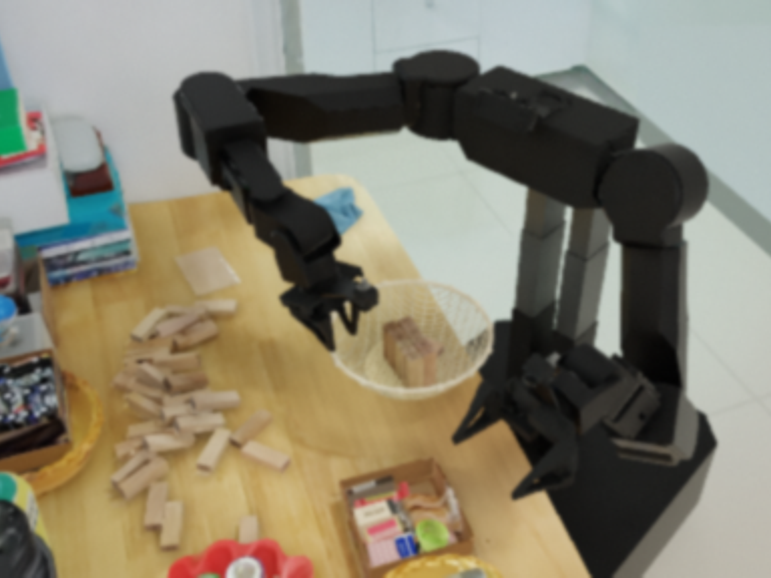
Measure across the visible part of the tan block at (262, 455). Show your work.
Actual size ≈ 7.0 cm
Edges: (243, 447), (288, 466)
Apparent size = √((288 - 243)² + (466 - 447)²) = 49 px
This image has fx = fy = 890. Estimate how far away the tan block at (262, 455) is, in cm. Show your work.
Depth = focal length · actual size / apparent size = 890 · 7.0 / 49 = 127.1 cm
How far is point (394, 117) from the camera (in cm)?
138.6
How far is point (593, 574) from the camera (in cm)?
165.4
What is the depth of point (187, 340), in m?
1.369
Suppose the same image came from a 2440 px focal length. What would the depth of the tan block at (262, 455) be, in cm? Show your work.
Depth = focal length · actual size / apparent size = 2440 · 7.0 / 49 = 348.6 cm
